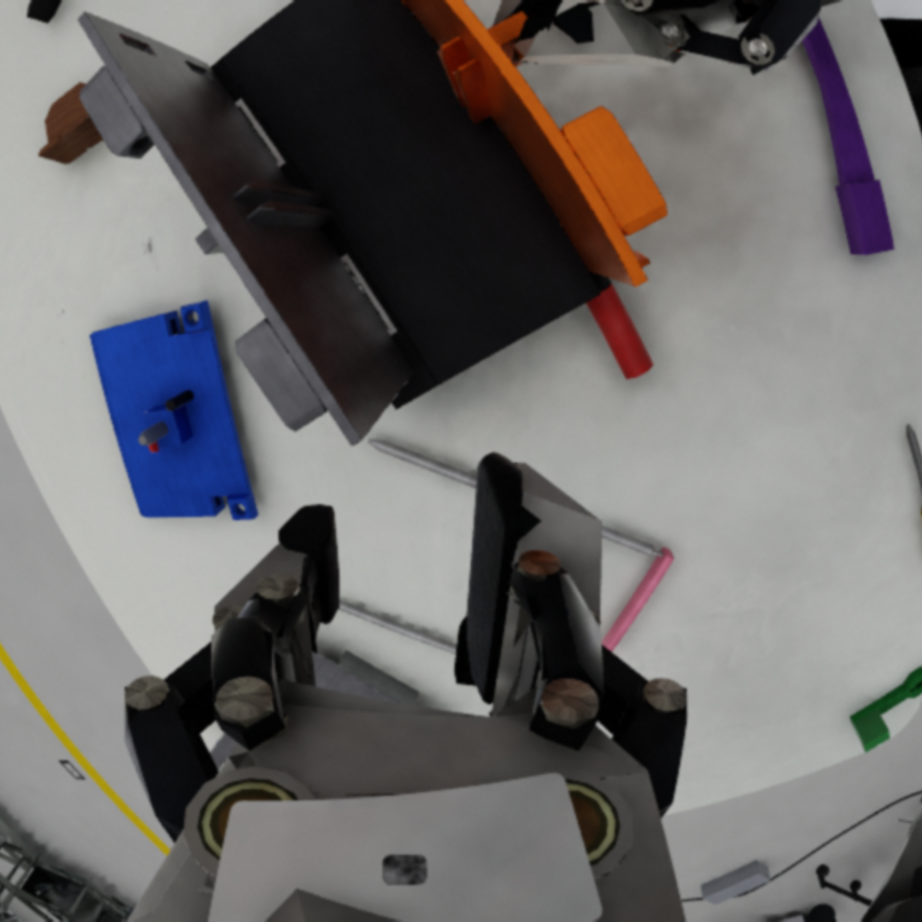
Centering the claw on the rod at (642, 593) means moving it 0.128 metres to the right and 0.097 metres down.
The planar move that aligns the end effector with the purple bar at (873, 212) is 0.216 metres to the right and 0.114 metres up.
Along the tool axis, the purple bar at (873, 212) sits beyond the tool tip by 0.073 metres.
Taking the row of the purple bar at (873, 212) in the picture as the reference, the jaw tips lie below it.
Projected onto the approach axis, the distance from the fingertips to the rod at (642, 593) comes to 0.085 metres.
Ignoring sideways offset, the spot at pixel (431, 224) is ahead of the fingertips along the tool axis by 0.096 metres.
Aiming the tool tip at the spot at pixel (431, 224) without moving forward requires 0.011 metres to the right and 0.080 metres up.
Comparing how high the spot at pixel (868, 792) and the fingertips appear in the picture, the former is lower.
